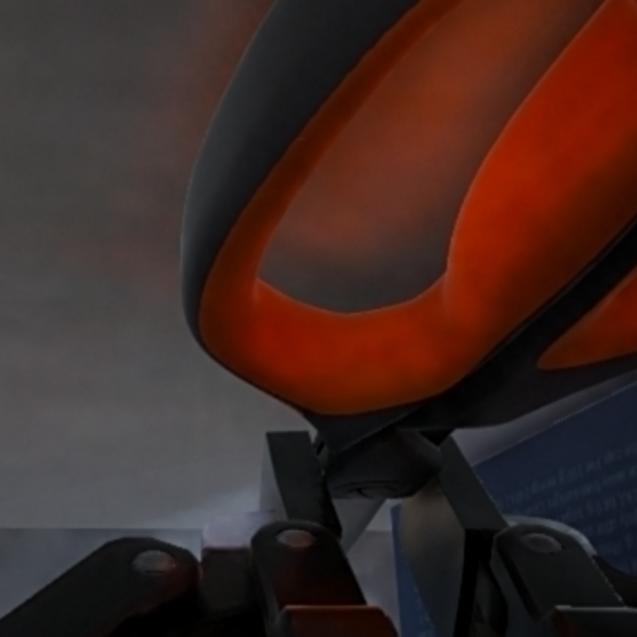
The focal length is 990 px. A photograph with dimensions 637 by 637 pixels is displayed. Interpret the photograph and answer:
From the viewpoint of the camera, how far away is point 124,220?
0.410 ft

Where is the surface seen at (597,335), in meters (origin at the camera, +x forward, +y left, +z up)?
(0.117, -0.031, -0.002)

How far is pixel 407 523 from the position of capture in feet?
0.556

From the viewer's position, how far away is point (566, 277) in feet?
0.316

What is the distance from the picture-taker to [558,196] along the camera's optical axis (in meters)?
0.088

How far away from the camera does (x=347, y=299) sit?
0.497 ft

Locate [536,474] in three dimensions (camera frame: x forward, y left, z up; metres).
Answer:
(0.213, -0.046, -0.033)

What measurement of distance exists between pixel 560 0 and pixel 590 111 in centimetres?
1.8

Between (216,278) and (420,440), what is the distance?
0.206 feet

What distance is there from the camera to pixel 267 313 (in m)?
0.116

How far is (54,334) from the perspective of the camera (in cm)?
15.6

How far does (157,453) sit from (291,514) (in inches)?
3.61

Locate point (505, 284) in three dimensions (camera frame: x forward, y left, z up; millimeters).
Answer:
(100, -18, 3)

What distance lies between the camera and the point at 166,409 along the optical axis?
0.194 meters

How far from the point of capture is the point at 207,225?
0.091m

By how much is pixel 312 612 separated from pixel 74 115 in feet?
0.189
